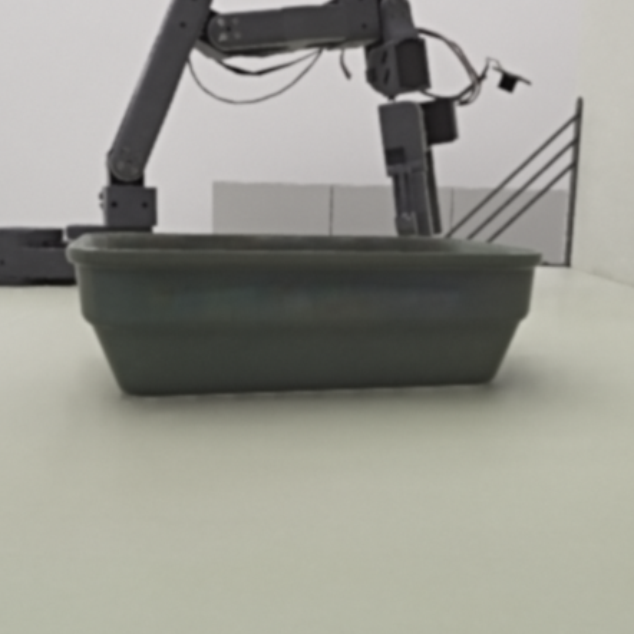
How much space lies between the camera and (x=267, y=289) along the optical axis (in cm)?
24.6

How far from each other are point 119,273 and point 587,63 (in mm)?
673

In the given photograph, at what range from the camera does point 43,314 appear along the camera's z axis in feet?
1.376

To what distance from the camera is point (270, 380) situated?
258mm

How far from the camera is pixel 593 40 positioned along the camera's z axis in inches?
29.47

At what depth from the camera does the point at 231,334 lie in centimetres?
25.0

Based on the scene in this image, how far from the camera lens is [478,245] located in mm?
330

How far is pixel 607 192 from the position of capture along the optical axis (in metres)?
0.694

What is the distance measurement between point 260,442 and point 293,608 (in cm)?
8.7

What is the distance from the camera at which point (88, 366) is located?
0.299 metres

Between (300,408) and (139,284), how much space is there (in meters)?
0.065

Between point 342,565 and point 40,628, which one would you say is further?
point 342,565

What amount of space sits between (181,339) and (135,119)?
0.314m

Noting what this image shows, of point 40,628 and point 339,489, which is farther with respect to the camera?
point 339,489

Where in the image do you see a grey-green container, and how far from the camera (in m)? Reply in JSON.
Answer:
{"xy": [215, 322], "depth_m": 0.245}

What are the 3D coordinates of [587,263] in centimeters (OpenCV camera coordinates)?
(27.0, -5.4, 74.6)

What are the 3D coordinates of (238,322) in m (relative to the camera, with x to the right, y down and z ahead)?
(-0.026, 0.002, 0.247)

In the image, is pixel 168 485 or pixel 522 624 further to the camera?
pixel 168 485
